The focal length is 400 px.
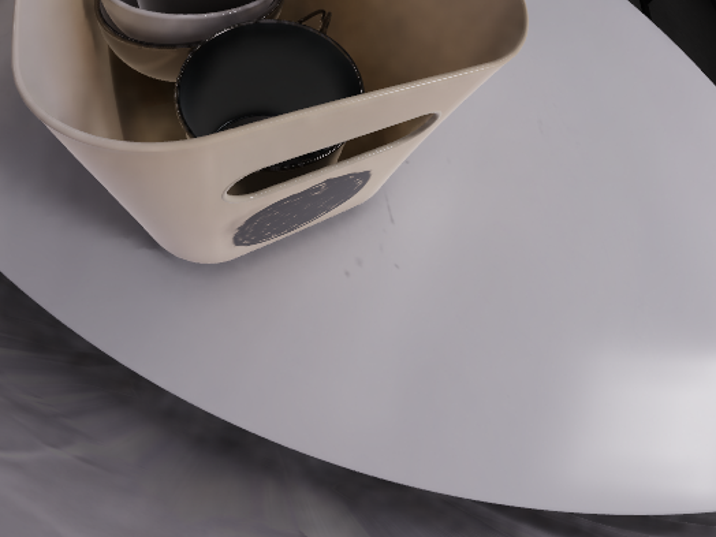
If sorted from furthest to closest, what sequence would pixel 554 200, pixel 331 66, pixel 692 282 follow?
1. pixel 692 282
2. pixel 554 200
3. pixel 331 66

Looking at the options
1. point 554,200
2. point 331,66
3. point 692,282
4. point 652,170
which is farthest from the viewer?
point 652,170

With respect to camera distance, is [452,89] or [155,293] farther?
[155,293]

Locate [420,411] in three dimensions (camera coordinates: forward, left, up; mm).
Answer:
(221, -34, -84)

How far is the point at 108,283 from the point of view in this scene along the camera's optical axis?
195 mm

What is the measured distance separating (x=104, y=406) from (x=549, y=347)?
38.1cm

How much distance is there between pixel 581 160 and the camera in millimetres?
307

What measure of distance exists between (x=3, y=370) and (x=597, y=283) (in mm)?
466

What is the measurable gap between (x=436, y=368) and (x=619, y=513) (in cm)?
21.1

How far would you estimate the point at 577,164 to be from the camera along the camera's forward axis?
0.304 meters

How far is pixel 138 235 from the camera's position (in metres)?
0.205

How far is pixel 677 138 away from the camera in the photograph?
0.376 m

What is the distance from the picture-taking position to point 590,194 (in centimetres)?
29.9

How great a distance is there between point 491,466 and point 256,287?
17.7cm

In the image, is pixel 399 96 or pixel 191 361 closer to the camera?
pixel 399 96

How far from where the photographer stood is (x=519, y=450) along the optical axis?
0.229 m

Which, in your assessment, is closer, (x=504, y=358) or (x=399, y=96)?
(x=399, y=96)

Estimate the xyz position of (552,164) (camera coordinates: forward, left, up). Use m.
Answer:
(0.295, -0.160, 0.085)

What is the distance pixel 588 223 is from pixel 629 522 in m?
0.741

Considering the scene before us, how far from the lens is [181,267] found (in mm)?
208

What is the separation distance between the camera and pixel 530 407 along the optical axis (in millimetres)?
238

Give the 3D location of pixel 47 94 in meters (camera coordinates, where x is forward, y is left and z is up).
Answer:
(0.086, 0.094, 0.045)

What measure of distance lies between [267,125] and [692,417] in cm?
42.8
